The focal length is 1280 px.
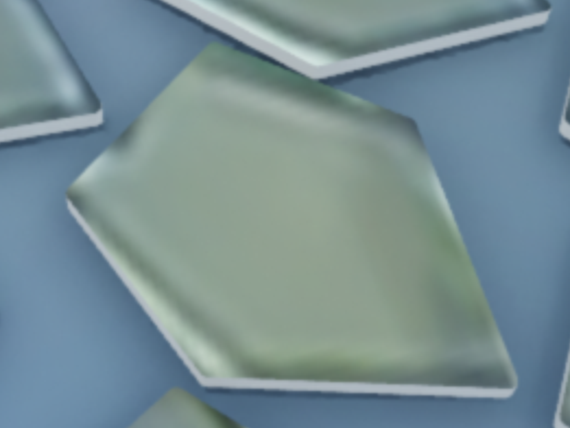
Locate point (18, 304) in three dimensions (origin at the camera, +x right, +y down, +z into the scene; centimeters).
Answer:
(-3.2, 1.1, 15.5)

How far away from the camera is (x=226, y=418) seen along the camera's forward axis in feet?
0.484

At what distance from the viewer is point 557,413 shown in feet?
0.502

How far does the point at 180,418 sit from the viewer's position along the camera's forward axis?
14.7 cm

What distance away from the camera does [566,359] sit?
16.0 cm

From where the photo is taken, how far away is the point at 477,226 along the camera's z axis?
16.6 cm

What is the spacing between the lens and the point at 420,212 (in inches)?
6.34

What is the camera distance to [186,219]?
0.156 metres

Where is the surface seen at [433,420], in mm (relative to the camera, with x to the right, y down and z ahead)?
(18, 24, 154)

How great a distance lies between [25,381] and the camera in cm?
15.1

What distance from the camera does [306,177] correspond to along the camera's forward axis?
0.528 ft

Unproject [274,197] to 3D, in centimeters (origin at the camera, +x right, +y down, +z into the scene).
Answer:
(-0.1, -0.2, 15.9)
